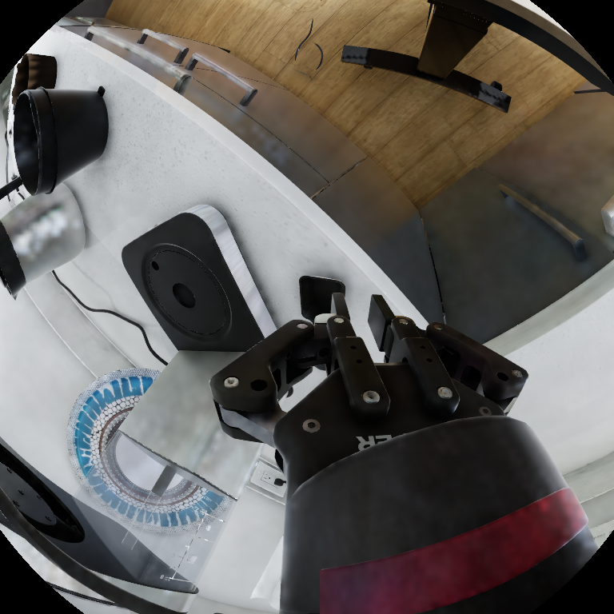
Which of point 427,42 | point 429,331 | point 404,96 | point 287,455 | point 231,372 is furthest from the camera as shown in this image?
point 404,96

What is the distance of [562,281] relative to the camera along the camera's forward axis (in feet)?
0.72

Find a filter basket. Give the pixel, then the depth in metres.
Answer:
(69, 132), 0.151 metres

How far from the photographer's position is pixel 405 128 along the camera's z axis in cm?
80.0

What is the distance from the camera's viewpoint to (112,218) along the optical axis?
0.30 metres

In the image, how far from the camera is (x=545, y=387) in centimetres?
23.5

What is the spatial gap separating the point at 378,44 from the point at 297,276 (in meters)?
1.07

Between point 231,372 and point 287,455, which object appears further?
point 231,372

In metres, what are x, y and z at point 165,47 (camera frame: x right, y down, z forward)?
(-0.345, -0.631, 0.338)

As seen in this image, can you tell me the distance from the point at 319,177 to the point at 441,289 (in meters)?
0.30

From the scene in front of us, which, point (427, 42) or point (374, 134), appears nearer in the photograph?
point (427, 42)

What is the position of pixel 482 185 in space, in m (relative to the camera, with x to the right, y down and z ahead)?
(0.507, -0.352, 0.579)

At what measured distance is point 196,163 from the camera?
215mm

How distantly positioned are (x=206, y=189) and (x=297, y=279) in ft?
0.43

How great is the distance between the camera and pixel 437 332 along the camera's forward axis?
0.385ft

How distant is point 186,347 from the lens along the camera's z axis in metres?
0.34

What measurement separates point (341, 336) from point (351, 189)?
1.176ft

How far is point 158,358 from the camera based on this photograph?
417mm
